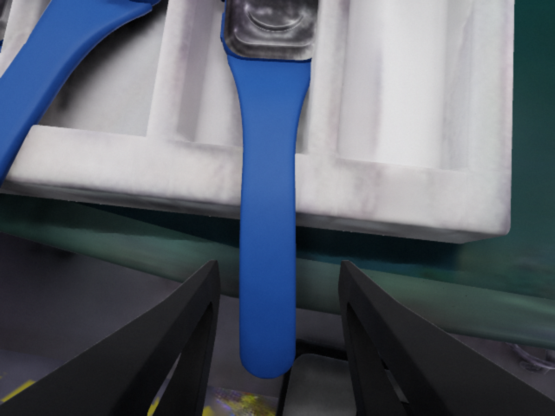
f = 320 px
How far into the scene is the blue strap watch at (268,200), counting from the camera, in inches? About 4.3 inches.
Estimate the distance from the camera to the spot at pixel (89,167). I need it in inches. It's 4.4 inches away.
The spot at pixel (467,121) or the spot at pixel (370,8): which one is nearer the camera? The nearer one is the spot at pixel (467,121).
Estimate the distance from the camera to the spot at pixel (30,196). I need it in inches. Somewhere near 5.5 inches.
I need the actual distance from the blue strap watch at (268,200) to the spot at pixel (370,8), not the on-screen one. I need it in inches. Best guess: 4.0 inches.
Say how far the spot at pixel (114,54) is from the spot at pixel (72,16). I need it in inches. Estimated: 0.7 inches.
